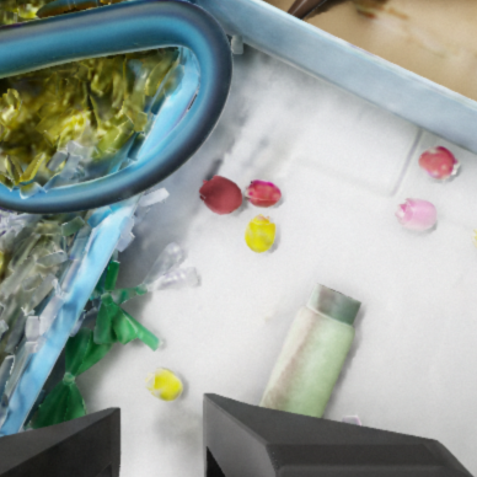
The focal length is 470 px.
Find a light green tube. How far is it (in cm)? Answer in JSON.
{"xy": [296, 368], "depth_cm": 12.4}
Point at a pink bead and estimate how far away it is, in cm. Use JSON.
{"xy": [416, 215], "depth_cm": 12.8}
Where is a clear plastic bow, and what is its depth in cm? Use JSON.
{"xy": [169, 260], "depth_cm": 13.4}
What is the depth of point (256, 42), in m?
0.13
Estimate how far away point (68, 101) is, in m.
0.12
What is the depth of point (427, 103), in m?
0.11
